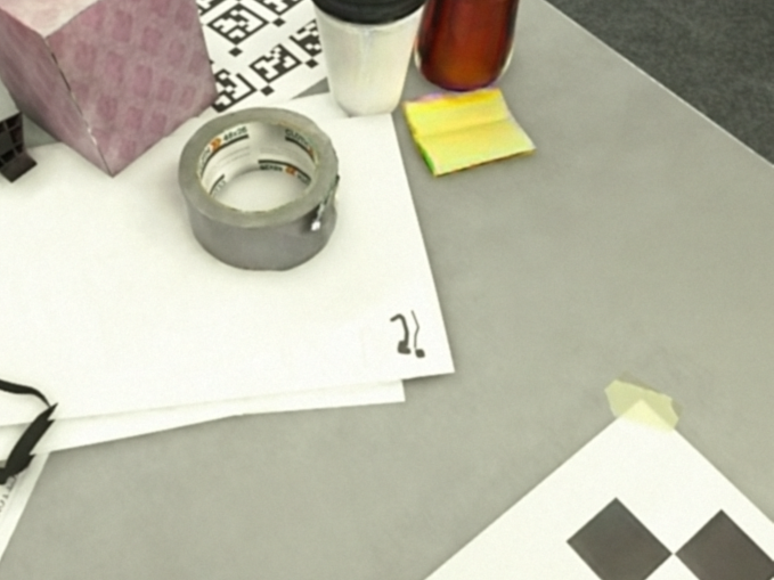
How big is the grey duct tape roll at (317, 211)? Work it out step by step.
Physical size ≈ 11.0 cm
Edge pixels: (258, 107), (258, 271)
Size in the image = 271 - 107 = 164 px
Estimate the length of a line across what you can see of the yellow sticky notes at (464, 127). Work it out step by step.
Physical size ≈ 7.8 cm
Edge pixels: (413, 140), (512, 115)
Size in the image = √((512 - 413)² + (140 - 115)²) = 102 px
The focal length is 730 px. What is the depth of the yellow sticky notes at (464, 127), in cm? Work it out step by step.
Distance = focal length × physical size / size in the image = 730 × 7.8 / 102 = 55.8 cm
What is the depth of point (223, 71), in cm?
58.2
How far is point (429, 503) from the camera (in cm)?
41.2
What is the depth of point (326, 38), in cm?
49.4
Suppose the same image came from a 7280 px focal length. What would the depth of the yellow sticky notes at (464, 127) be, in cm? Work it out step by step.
Distance = focal length × physical size / size in the image = 7280 × 7.8 / 102 = 556.7 cm
